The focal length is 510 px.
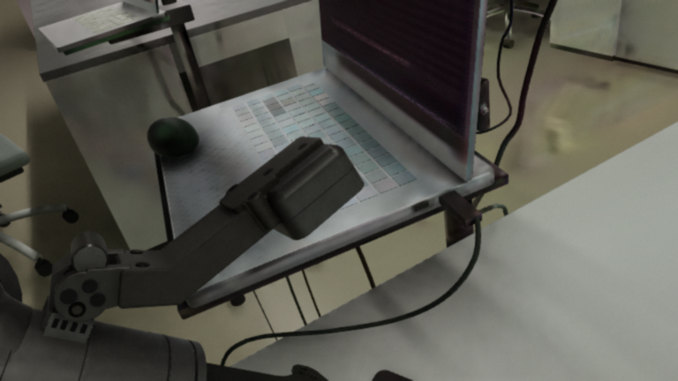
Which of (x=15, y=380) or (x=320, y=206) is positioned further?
(x=320, y=206)

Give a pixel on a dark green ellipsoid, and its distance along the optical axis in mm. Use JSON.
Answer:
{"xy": [179, 144], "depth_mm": 545}

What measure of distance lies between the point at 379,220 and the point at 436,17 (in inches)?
6.43

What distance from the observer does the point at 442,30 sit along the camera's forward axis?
38.8cm

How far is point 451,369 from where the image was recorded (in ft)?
1.409

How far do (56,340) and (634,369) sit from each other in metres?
0.406

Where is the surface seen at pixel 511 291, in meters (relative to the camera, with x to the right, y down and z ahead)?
(0.166, 0.097, 0.490)

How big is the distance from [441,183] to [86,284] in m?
0.297

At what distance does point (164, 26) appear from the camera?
1.285 meters

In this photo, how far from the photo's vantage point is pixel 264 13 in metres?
1.754

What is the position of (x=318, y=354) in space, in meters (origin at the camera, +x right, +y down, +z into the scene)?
(-0.019, 0.151, 0.467)

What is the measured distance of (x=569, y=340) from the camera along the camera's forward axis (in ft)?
1.418

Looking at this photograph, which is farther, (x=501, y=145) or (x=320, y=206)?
(x=501, y=145)

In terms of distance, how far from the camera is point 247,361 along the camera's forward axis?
18.74 inches

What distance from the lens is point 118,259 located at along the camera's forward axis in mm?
207

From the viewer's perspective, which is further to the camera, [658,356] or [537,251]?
[537,251]

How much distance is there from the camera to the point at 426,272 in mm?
534

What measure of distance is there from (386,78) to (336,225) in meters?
0.178
